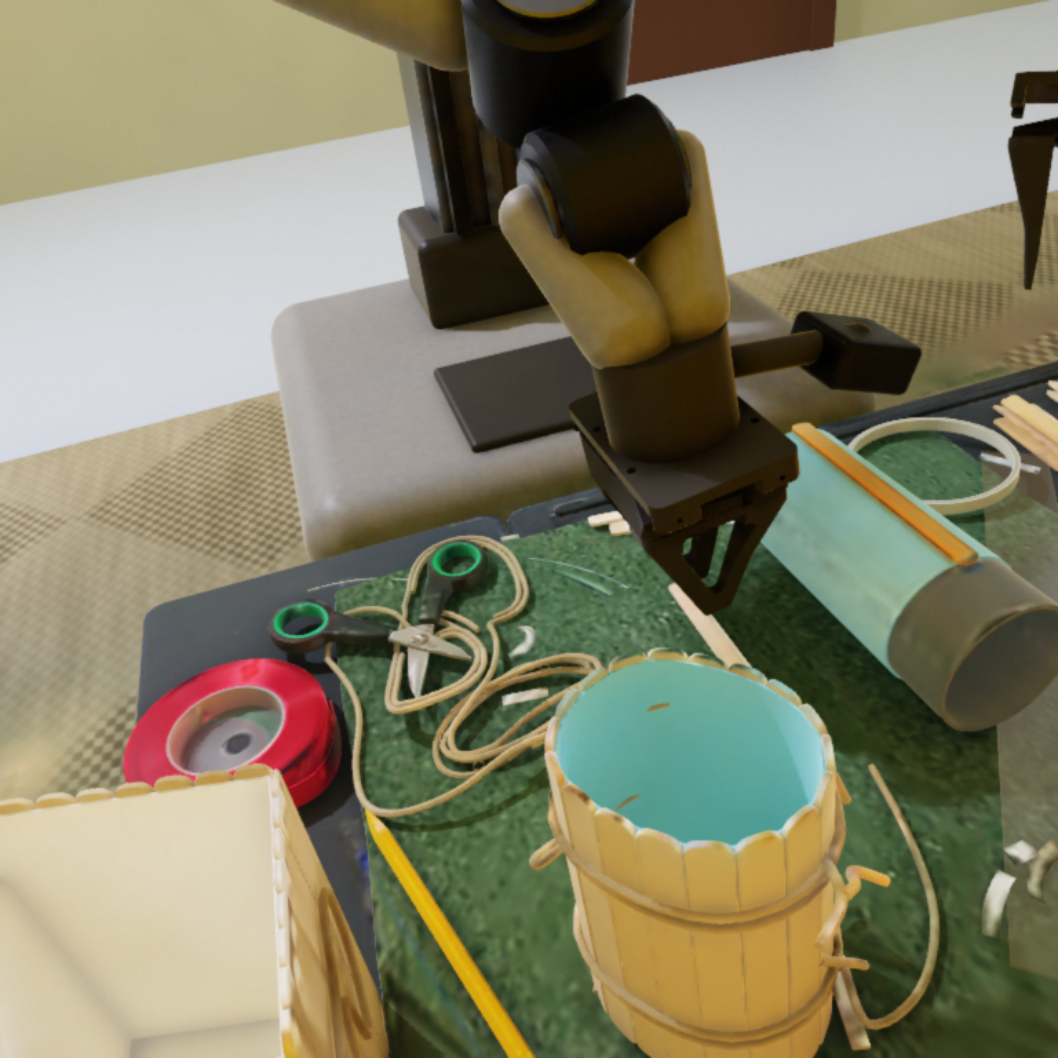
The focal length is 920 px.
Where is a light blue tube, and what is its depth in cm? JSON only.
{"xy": [949, 656], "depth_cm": 35.8}
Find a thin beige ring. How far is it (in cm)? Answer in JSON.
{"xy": [960, 427], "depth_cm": 56.6}
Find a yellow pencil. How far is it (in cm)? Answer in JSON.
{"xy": [456, 951], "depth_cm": 33.1}
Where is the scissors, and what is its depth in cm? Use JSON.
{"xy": [342, 628], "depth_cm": 47.7}
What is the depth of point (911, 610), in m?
0.378
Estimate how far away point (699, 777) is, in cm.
29.5
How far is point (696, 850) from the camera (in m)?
0.209
